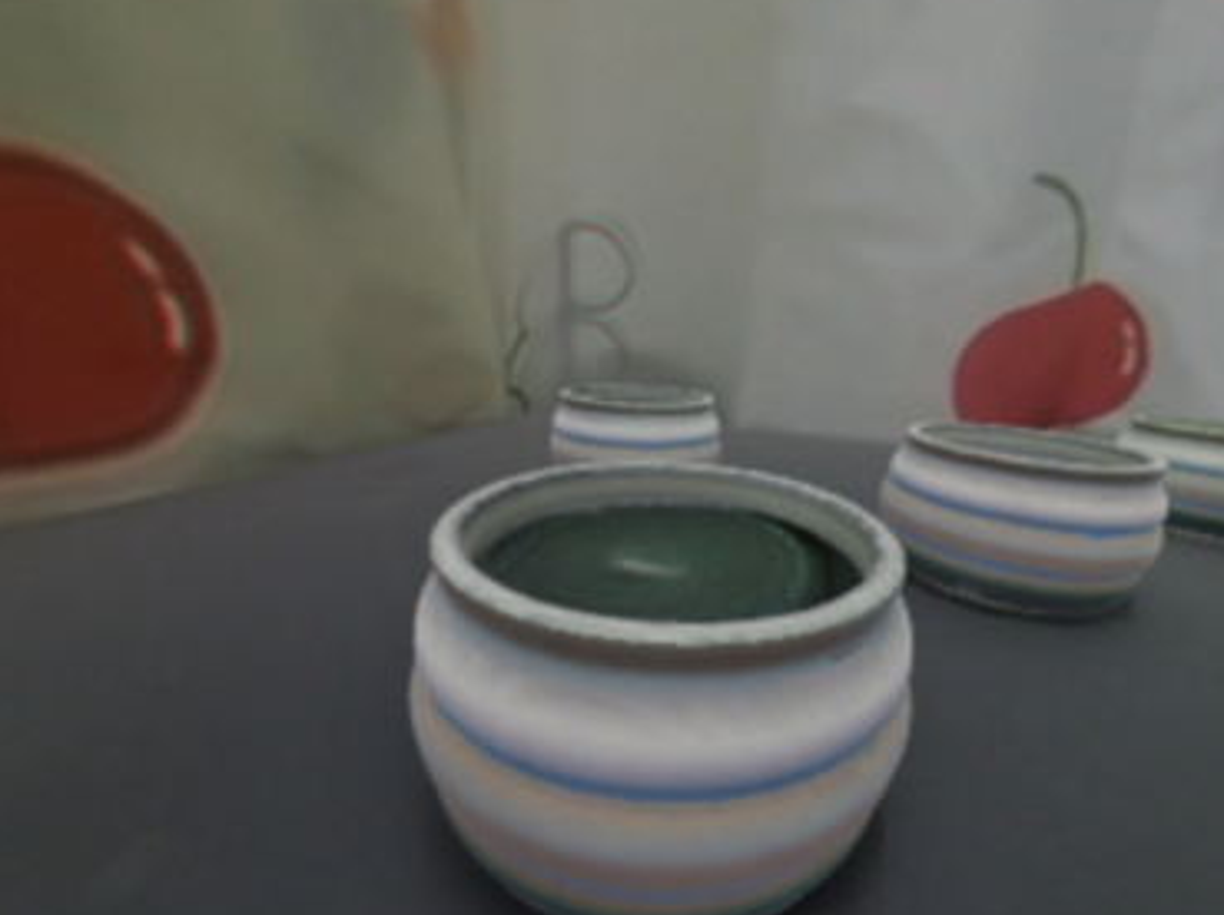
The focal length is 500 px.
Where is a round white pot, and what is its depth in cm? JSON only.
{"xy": [691, 711], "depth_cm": 4.0}
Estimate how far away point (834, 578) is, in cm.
6.6
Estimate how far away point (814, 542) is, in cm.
7.7
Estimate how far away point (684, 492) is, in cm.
9.1
